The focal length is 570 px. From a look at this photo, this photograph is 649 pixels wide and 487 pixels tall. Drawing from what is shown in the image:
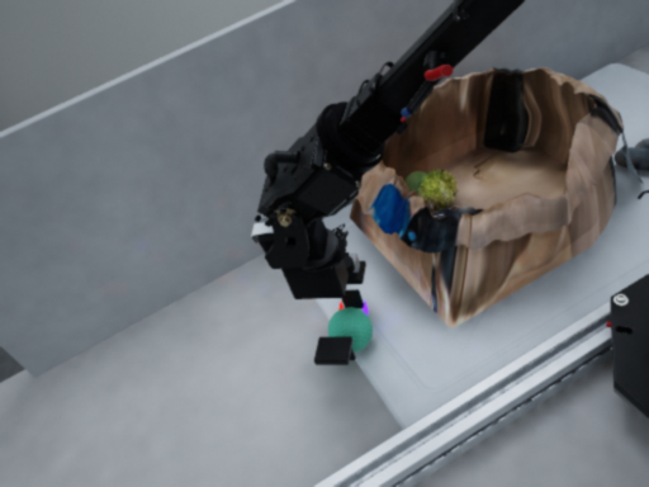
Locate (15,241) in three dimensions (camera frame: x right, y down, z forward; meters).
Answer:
(-0.301, -0.002, 0.559)

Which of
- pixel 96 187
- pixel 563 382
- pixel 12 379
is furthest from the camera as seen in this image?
pixel 12 379

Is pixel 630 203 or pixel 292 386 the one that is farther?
pixel 630 203

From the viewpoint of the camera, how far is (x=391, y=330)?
0.563 metres

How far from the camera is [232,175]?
62.6 centimetres

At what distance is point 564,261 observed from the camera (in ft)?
1.854

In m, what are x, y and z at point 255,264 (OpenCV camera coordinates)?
(-0.084, 0.025, 0.694)

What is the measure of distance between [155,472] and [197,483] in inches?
1.84

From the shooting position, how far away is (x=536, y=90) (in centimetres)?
62.2

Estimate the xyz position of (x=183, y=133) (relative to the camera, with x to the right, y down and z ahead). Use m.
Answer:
(-0.142, -0.110, 0.576)

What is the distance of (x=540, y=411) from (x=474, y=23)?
326 mm

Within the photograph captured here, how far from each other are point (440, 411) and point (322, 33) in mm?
382

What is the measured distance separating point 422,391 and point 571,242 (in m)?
0.204

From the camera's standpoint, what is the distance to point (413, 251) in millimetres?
555

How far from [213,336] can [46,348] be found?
0.621 ft

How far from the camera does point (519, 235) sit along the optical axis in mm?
494

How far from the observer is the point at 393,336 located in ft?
1.827

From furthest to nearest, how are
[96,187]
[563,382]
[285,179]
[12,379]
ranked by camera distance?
[12,379]
[96,187]
[563,382]
[285,179]

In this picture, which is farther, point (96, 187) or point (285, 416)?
point (96, 187)

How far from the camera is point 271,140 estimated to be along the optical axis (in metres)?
0.624

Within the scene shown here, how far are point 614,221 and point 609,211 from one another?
14 millimetres

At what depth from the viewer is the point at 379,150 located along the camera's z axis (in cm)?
36.4

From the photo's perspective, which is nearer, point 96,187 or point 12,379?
point 96,187
